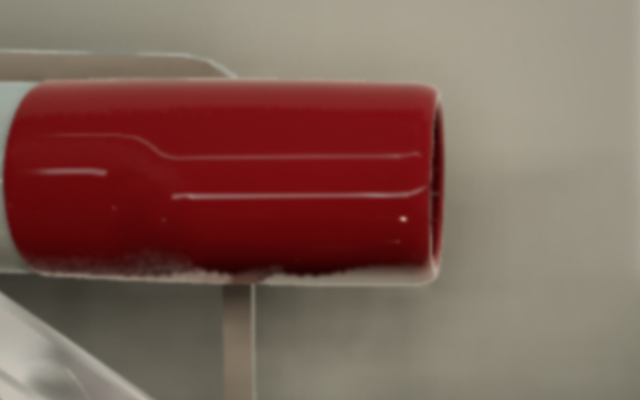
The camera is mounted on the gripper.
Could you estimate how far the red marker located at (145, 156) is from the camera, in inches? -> about 3 in
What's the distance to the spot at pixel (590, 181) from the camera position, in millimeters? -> about 111 mm
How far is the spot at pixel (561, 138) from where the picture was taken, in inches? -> about 4 in
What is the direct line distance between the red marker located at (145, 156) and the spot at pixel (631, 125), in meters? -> about 0.06 m
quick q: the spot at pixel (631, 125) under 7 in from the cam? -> yes
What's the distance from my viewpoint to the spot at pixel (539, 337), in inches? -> about 5 in
